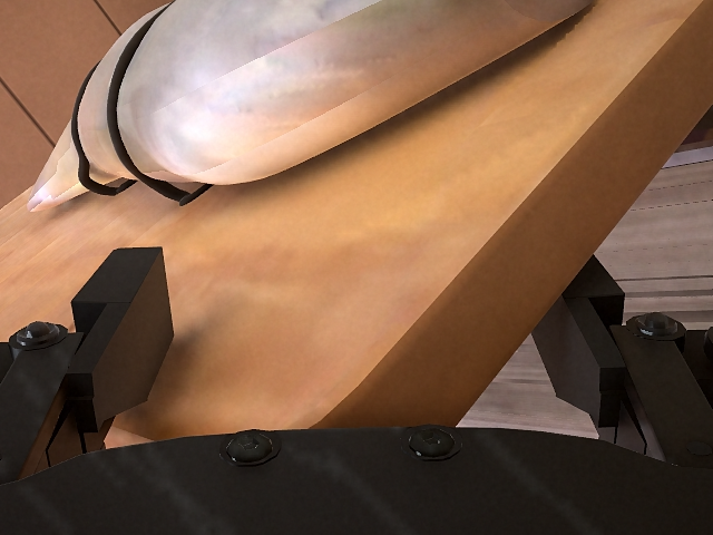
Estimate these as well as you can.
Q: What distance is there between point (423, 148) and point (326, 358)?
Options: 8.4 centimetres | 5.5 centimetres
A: 5.5 centimetres
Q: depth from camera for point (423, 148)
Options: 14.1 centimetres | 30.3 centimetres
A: 14.1 centimetres
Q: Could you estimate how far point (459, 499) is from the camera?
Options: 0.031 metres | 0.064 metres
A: 0.064 metres
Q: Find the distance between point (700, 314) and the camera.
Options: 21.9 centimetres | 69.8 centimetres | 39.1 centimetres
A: 21.9 centimetres
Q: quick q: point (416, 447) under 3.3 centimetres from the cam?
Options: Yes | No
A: No
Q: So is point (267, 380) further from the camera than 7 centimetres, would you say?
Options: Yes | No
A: Yes
